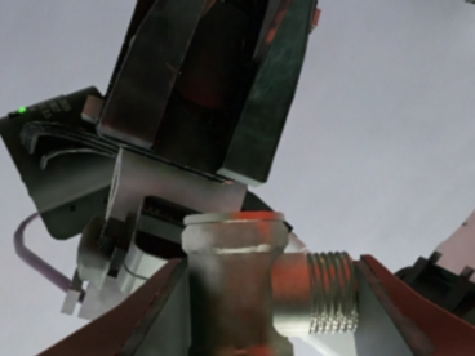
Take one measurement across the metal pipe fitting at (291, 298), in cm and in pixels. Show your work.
Actual span ≈ 4.1 cm
Edges: (189, 304), (358, 295)
Span in the image = √((358 - 189)² + (304 - 295)²) = 169 px
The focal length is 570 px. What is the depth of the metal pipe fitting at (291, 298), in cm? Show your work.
Depth = focal length · actual span / span in the image = 570 · 4.1 / 169 = 13.8 cm
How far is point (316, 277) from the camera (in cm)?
13.6
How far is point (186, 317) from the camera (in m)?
0.139
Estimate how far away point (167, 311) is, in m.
0.115
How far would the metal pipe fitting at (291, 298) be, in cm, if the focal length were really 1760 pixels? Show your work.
Depth = focal length · actual span / span in the image = 1760 · 4.1 / 169 = 42.7 cm
